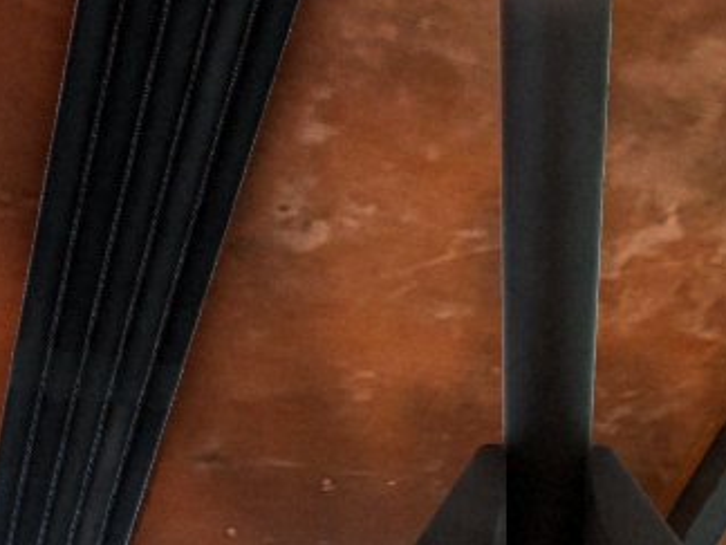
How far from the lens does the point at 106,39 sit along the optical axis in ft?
0.918

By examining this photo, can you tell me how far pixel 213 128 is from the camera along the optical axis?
0.301 meters

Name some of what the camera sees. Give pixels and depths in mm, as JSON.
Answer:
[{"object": "black rod", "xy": [547, 207], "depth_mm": 87}]

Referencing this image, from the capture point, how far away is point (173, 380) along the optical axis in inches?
14.42

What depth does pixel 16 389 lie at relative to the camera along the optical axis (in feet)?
1.185

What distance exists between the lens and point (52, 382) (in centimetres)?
36.1

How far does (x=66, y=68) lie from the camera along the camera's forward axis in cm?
28.6

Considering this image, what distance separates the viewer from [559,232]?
0.088 m

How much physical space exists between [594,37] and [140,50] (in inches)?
8.74

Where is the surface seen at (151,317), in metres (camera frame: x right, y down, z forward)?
(-0.072, 0.015, 0.345)

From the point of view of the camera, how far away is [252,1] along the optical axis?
0.276 m

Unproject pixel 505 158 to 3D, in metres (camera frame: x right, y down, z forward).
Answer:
(0.013, -0.011, 0.088)
